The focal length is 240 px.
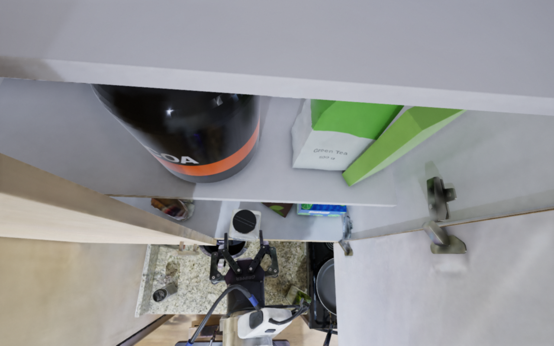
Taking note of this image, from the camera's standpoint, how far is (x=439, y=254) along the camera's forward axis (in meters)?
0.336

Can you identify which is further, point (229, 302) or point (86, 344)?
point (86, 344)

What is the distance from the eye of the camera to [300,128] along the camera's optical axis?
420mm

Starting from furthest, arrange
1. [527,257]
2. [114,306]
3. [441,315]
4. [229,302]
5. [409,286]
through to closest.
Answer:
1. [114,306]
2. [229,302]
3. [409,286]
4. [441,315]
5. [527,257]

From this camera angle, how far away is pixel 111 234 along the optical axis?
15.08 inches

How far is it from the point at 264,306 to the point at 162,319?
143.8 centimetres

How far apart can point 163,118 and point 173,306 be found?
4.187ft

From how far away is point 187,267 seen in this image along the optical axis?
1.273 metres

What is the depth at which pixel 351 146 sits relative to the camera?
14.66 inches

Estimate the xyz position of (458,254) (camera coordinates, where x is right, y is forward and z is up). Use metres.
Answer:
(0.230, 0.306, -0.104)

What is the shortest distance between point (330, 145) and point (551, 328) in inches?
11.48

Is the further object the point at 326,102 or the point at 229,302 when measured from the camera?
the point at 229,302

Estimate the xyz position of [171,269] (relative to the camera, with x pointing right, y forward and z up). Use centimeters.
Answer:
(-55.3, 126.2, -50.6)

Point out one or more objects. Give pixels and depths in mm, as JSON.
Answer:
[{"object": "cupboard door", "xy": [28, 209], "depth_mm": 164}]

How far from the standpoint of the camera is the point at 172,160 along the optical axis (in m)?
0.332

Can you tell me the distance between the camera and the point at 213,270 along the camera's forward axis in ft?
1.617

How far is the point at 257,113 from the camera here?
0.346 meters

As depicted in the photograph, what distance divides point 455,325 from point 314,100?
1.129ft
